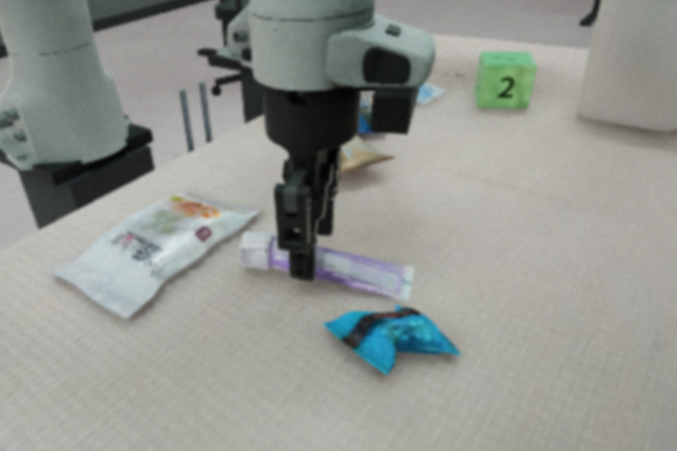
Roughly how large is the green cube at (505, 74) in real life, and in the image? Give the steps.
Actual span ≈ 8.7 cm
Edges: (505, 51), (505, 108)
Span in the image = 108 - 51 = 57 px
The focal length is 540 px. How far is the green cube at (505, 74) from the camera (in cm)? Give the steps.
Distance = focal length · actual span / span in the image = 540 · 8.7 / 57 = 82.4 cm
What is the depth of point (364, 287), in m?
0.48
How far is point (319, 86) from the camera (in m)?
0.37
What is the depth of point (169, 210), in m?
0.58
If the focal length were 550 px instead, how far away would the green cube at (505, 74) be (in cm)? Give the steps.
Distance = focal length · actual span / span in the image = 550 · 8.7 / 57 = 83.9 cm
